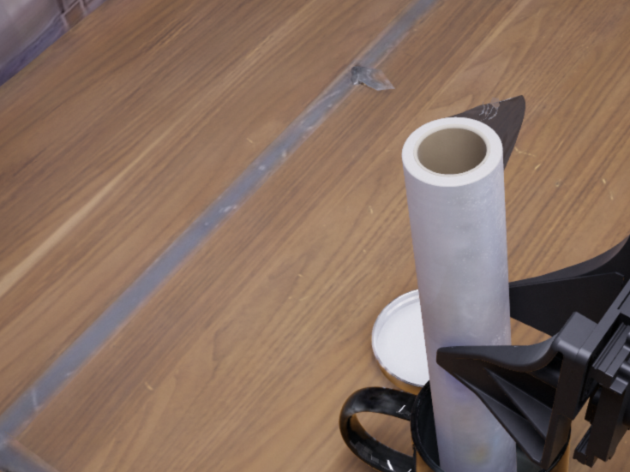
From the viewpoint of this photo, the spot at pixel (423, 51) is 1.107m away.
The depth of the spot at pixel (122, 164) is 1.053m.
Looking through the camera, the spot at pixel (533, 72) is about 1.073m away.
